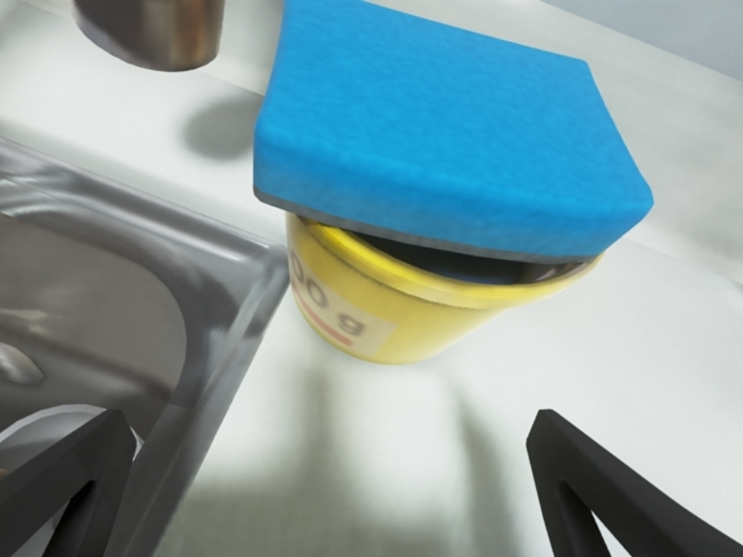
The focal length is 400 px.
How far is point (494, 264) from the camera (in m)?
0.158
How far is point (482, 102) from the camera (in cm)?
10.2
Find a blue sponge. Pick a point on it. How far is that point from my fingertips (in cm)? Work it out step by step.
Where the fingertips would meet: pixel (330, 425), depth ≈ 9.8 cm
Blue sponge: pixel (504, 186), depth ≈ 8.6 cm
Forward = object depth − fingertip depth = 8.6 − 9.8 = -1.2 cm
Right of the fingertips ≈ 3.8 cm
Down from the fingertips ≈ -5.5 cm
Distance = √(forward² + right² + down²) = √((-1.2)² + 3.8² + (-5.5)²) = 6.8 cm
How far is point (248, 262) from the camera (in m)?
0.196
